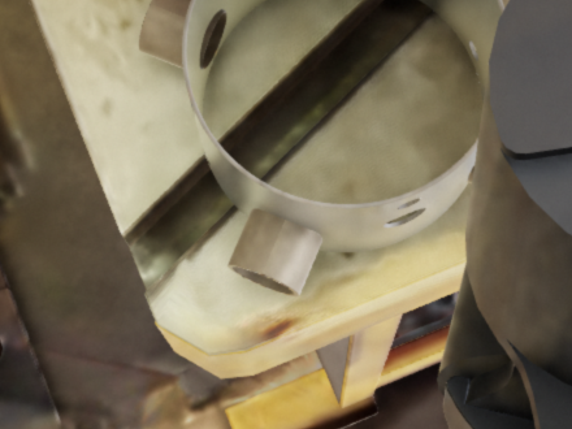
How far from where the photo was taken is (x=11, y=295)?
128.7 cm

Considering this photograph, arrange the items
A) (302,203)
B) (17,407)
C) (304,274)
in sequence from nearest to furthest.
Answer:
1. (302,203)
2. (304,274)
3. (17,407)

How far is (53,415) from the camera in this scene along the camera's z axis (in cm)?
126.3

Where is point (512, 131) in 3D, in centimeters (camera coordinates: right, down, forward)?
(3.0, -1.1, 21.4)

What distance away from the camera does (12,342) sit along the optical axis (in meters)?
1.28

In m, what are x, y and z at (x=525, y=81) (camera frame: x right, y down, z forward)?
(0.033, -0.018, 0.217)

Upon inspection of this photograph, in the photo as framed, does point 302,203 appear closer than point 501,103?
No

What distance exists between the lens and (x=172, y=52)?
542mm

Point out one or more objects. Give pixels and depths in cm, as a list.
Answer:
- grey punched metal cylinder (196,35): 52.4 cm

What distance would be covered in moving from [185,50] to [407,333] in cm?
79.7

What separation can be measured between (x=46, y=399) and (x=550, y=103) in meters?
1.09

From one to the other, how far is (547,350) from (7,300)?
1068 mm

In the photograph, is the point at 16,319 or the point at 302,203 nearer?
the point at 302,203

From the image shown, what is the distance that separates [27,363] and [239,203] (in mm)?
759

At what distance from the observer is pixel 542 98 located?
0.22 meters

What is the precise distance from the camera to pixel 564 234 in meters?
0.21

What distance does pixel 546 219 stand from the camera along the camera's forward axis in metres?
0.21

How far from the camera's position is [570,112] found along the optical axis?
215mm
